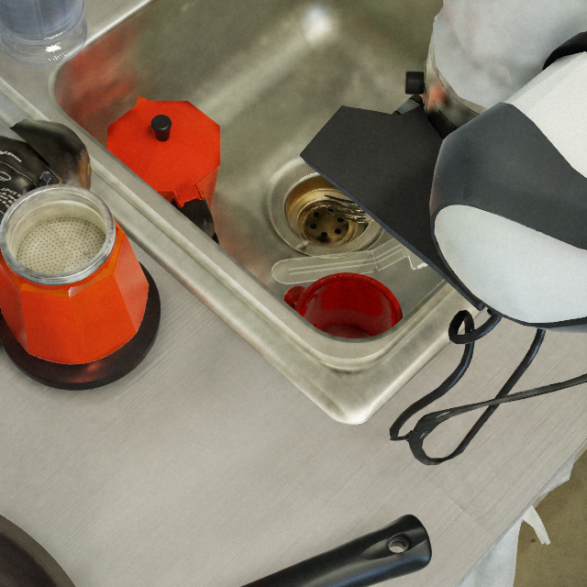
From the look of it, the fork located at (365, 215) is 1044 mm from the camera.
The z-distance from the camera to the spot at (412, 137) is 581 mm.
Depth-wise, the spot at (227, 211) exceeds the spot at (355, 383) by 287 mm.
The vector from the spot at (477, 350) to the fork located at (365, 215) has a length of 301 mm.
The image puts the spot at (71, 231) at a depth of 708 mm.
